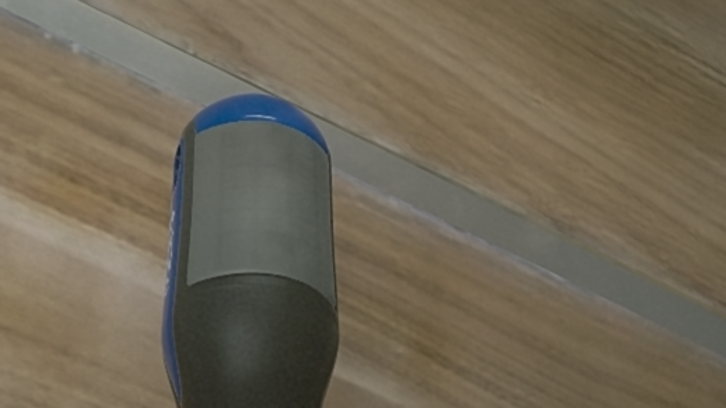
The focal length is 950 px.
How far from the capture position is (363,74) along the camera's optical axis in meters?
0.408

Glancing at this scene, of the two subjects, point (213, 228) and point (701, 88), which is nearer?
point (213, 228)

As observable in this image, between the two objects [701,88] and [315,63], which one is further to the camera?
[701,88]

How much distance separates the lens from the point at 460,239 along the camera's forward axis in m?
0.404

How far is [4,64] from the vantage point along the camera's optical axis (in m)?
0.336

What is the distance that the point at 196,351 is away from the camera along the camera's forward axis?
0.163 meters

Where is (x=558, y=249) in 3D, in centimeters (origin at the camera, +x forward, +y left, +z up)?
(42.6, -8.4, -2.0)

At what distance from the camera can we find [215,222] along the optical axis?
17.5cm

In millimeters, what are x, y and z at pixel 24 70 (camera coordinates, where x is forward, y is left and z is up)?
(339, 126, 50)

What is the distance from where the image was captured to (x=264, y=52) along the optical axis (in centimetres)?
38.9

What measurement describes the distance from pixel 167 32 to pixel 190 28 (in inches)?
0.41

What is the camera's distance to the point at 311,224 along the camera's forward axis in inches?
7.11

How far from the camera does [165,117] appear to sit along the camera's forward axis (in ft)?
1.180

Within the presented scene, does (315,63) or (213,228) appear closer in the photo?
(213,228)

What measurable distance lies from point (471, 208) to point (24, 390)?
200 mm

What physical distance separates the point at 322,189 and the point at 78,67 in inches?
7.65
